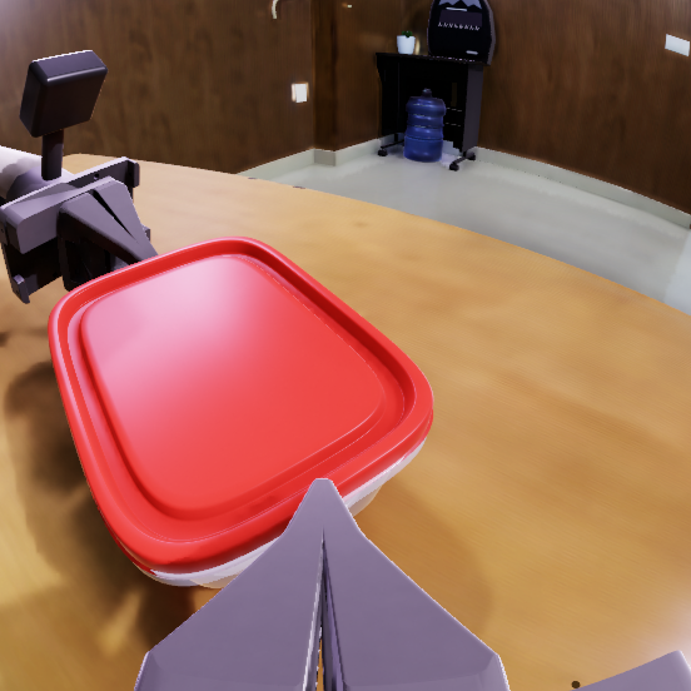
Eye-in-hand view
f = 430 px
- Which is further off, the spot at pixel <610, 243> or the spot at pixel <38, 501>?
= spot at pixel <610, 243>
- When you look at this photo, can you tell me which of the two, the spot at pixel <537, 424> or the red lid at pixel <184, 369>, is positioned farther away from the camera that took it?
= spot at pixel <537, 424>
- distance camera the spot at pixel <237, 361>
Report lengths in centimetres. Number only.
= 15.2
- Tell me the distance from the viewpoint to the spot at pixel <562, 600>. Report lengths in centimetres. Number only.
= 13.7
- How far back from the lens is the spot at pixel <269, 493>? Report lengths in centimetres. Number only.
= 11.9
